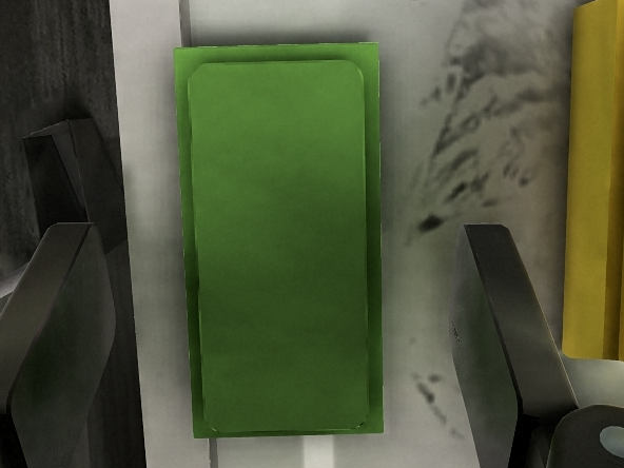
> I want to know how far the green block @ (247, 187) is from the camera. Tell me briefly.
That's 11.5 centimetres.
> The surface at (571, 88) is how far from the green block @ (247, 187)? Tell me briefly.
It's about 6.4 centimetres.
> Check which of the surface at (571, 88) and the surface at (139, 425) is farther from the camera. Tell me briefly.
The surface at (139, 425) is further.
